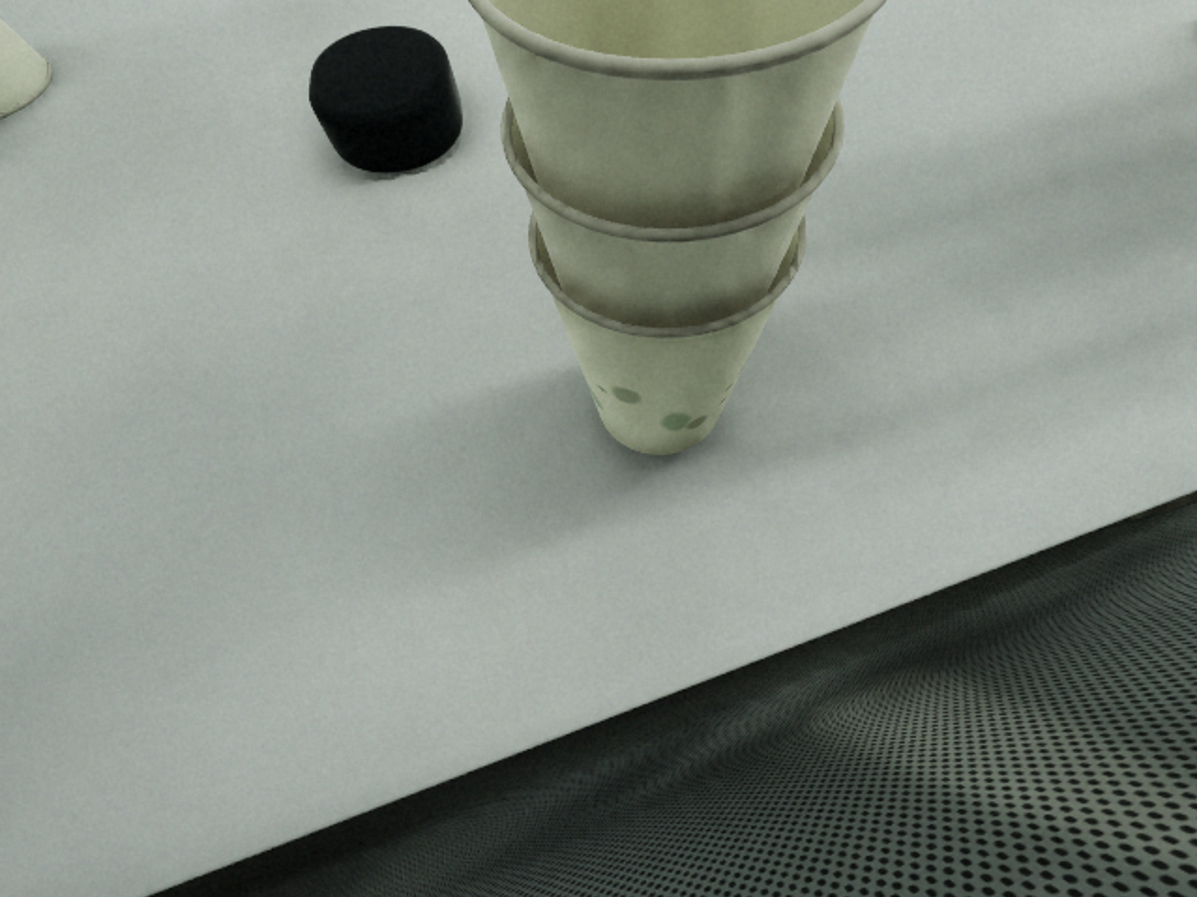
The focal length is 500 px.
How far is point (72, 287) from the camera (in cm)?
24.7
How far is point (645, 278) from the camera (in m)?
0.109
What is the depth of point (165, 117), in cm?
29.4
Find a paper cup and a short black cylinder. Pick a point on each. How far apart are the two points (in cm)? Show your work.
Paper cup: pixel (667, 403), depth ≈ 15.9 cm
Short black cylinder: pixel (398, 81), depth ≈ 25.3 cm
Gap across the image ≈ 22.2 cm
Depth gap = 25.3 - 15.9 = 9.4 cm
Total distance = √(gap across the image² + depth gap²) = √(22.2² + 9.4²) = 24.1 cm
